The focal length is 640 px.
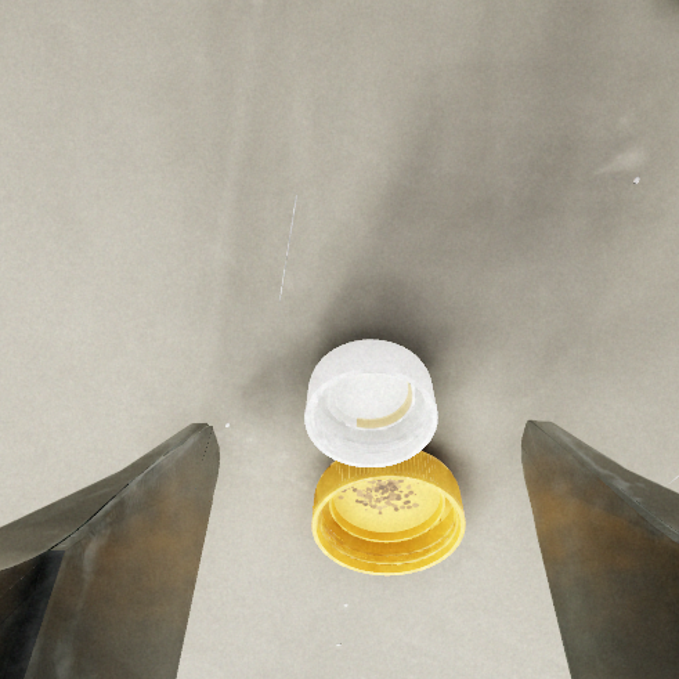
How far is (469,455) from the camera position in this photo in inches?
6.74

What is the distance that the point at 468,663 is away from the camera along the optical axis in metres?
0.23

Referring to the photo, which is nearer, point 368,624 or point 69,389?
point 69,389

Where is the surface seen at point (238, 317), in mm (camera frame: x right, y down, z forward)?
(-23, -5, 147)

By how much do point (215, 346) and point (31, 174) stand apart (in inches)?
2.09

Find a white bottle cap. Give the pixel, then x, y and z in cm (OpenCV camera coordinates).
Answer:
(393,411), at (1.3, 1.8, 16.0)

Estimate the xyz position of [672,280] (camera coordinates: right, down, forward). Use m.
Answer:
(0.072, -0.013, 0.139)

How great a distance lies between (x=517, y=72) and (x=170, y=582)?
114 millimetres

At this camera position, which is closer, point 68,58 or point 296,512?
point 68,58

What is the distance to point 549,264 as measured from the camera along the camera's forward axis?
13.8cm

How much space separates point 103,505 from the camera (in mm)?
95

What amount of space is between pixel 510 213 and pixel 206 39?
67mm

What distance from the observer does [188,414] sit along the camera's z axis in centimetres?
16.5

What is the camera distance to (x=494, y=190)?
0.13 meters

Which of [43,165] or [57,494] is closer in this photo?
[43,165]

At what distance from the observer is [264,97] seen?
0.391ft

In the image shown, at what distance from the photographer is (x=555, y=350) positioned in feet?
0.49

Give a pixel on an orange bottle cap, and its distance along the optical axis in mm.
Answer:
(394, 501), 179 mm
